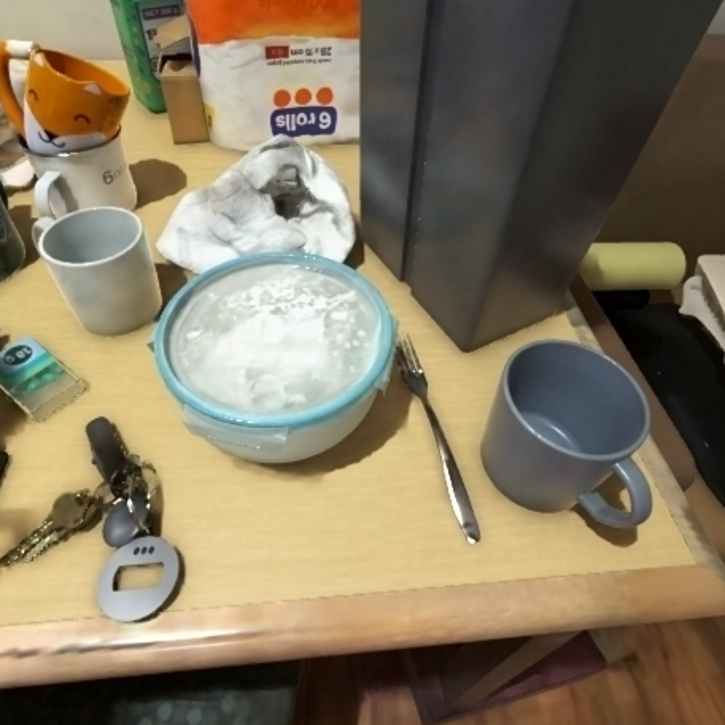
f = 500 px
* **estimated depth of the blue-grey mug located at (550, 447):** 292 millimetres
* **the orange mug located at (67, 110)/point (547, 100) farther from lens:** the orange mug located at (67, 110)
* **range the blue-grey mug located at (550, 447) to the orange mug located at (67, 110):** 482 millimetres
* **3D dist point (547, 100) to the dark grey bin located at (519, 83):** 19 millimetres
